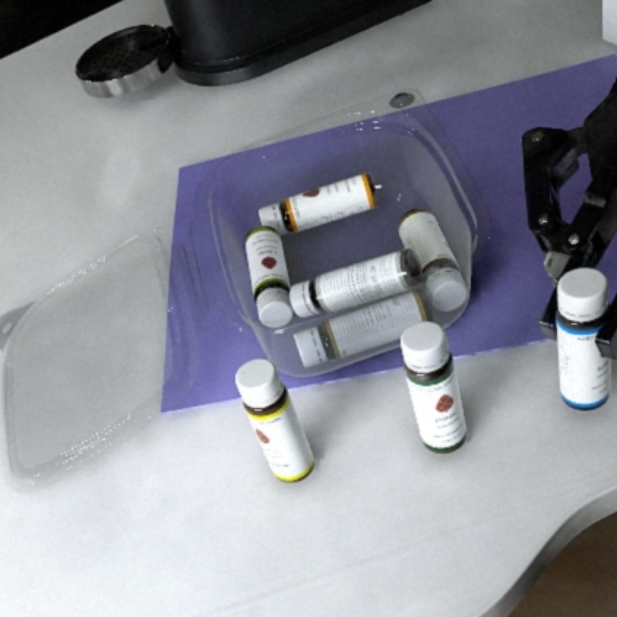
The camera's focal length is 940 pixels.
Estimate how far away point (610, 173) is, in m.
0.442
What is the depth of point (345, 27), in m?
0.788
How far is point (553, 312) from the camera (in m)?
0.442
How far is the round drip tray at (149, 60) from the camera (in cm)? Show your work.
Real span: about 9.5 cm
Opposite edges: (78, 81), (179, 38)
Apparent span = sqrt((179 - 78)^2 + (81 - 38)^2) = 110 px
Distance from the camera = focal length * real span / apparent span = 940 * 9.5 / 110 = 81.2 cm
